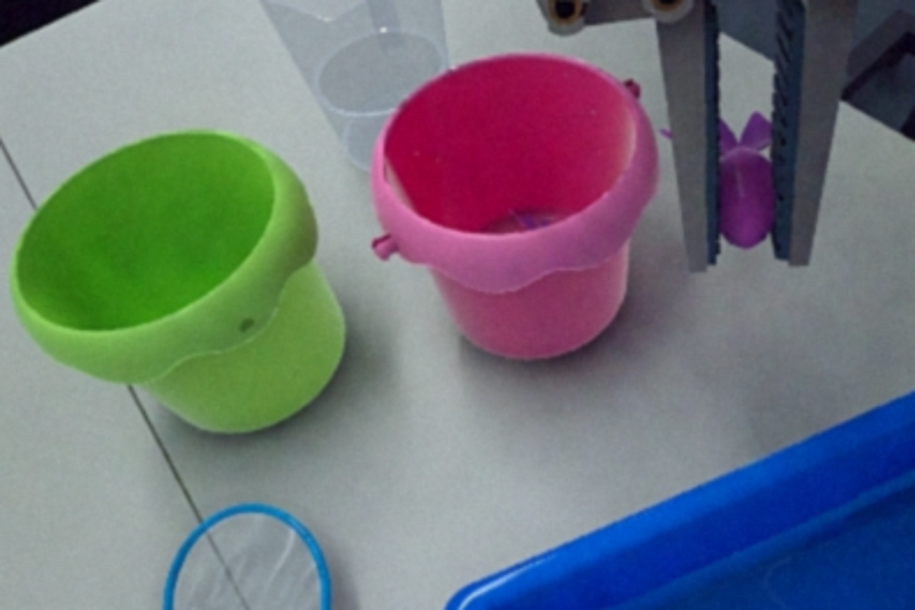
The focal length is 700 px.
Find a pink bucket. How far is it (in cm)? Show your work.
Pixel: (571, 118)
Edges: (463, 334), (553, 53)
Apparent size = √((553 - 463)² + (334 - 53)²) = 295 px
Physical size ≈ 13.0 cm
Distance = focal length · physical size / apparent size = 700 · 13.0 / 295 = 30.8 cm
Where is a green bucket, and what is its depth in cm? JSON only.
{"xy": [105, 259], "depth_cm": 31.6}
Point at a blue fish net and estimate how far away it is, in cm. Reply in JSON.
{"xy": [262, 608], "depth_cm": 28.2}
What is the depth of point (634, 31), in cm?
46.1
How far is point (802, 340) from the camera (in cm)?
32.6
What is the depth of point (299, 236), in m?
0.274
